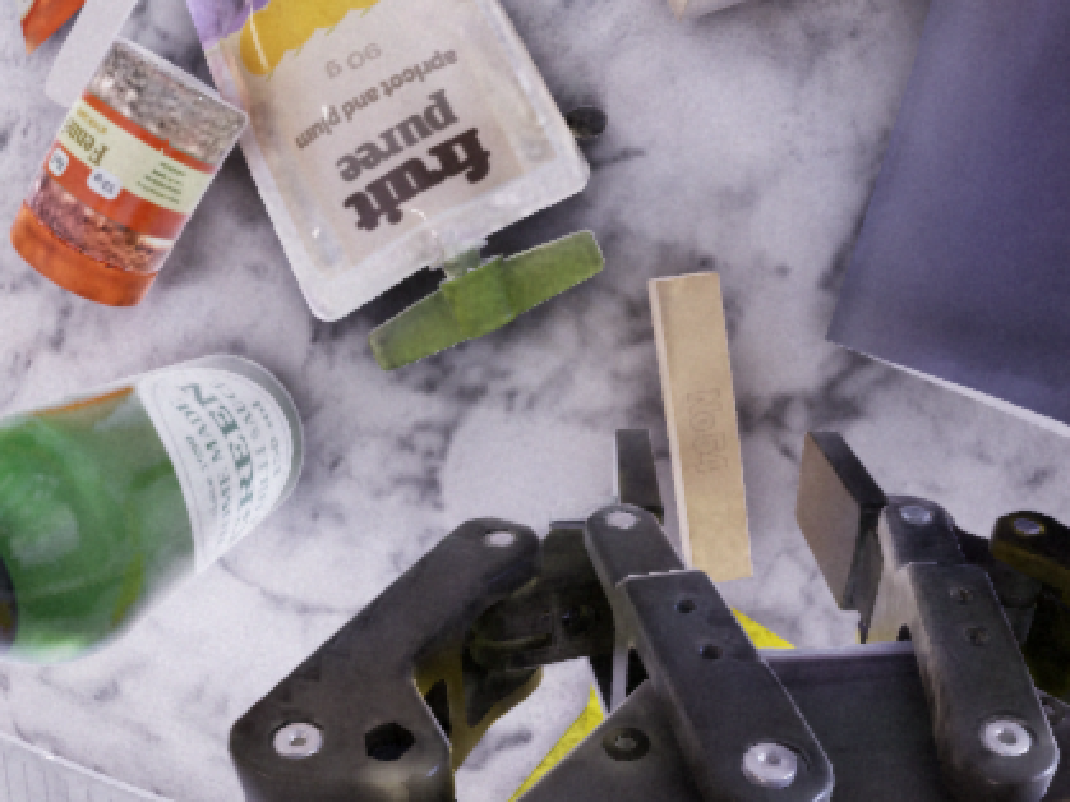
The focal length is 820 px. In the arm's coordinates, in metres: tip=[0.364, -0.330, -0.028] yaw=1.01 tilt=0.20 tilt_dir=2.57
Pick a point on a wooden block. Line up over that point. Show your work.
Wooden block: at (690, 371)
Where the gripper would land: (706, 448)
Offset right in the image ~ -0.004 m
Offset up in the image ~ 0.018 m
Image right, in the arm's axes = (cos(yaw), sin(yaw)) = (cos(1.01), sin(1.01)) = (0.532, 0.847)
Image up, in the arm's axes = (-sin(yaw), cos(yaw)) = (-0.847, 0.532)
Move = offset right * image right + offset up * image up = -0.004 * (0.532, 0.847) + 0.018 * (-0.847, 0.532) = (-0.017, 0.006) m
New position = tip + move = (0.364, -0.330) + (-0.017, 0.006) = (0.347, -0.324) m
Distance to move = sqrt((-0.017)**2 + 0.006**2) = 0.018 m
Lined up before moving (within 0.02 m)? 0.018 < 0.02, so yes
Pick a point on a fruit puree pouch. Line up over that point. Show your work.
Fruit puree pouch: at (376, 21)
Where the gripper would land: (706, 448)
Offset right in the image ~ -0.080 m
Offset up in the image ~ 0.102 m
Image right, in the arm's axes = (cos(yaw), sin(yaw)) = (cos(1.01), sin(1.01)) = (0.532, 0.847)
Image up, in the arm's axes = (-sin(yaw), cos(yaw)) = (-0.847, 0.532)
Move = offset right * image right + offset up * image up = -0.080 * (0.532, 0.847) + 0.102 * (-0.847, 0.532) = (-0.129, -0.013) m
New position = tip + move = (0.364, -0.330) + (-0.129, -0.013) = (0.235, -0.343) m
Distance to move = sqrt((-0.129)**2 + (-0.013)**2) = 0.130 m
Lined up before moving (within 0.02 m)? 0.130 >= 0.02, so no
